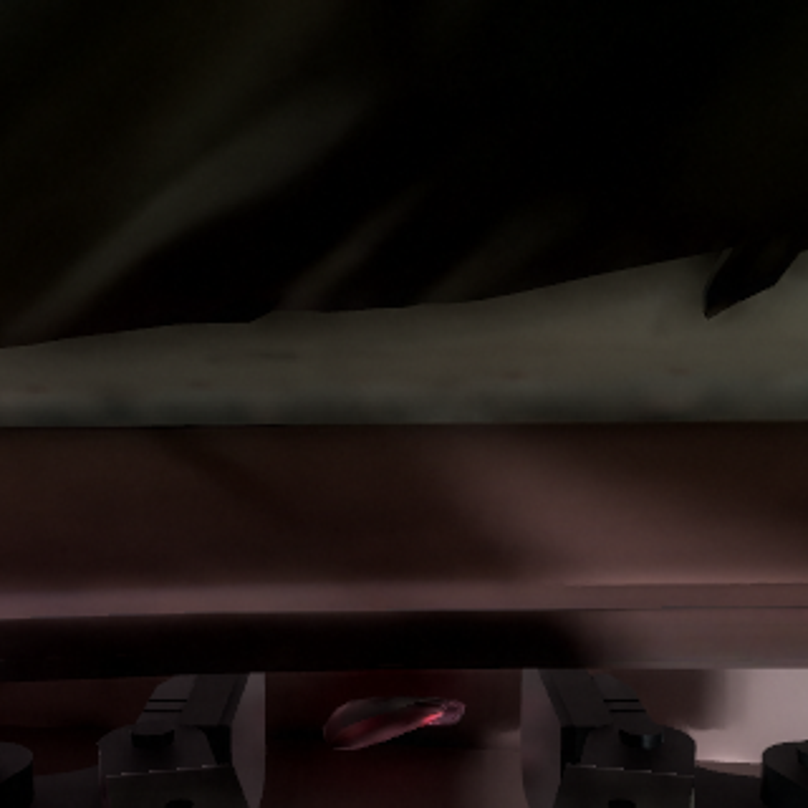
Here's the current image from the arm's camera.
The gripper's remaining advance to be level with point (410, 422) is 1.6 cm.
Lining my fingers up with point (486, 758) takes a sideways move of 1.6 cm right.
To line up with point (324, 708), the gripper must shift left.
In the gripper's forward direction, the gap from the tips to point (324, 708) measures 3.2 cm.
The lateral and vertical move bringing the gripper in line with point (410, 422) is 0.3 cm right and 4.1 cm up.
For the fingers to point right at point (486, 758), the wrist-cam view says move down.
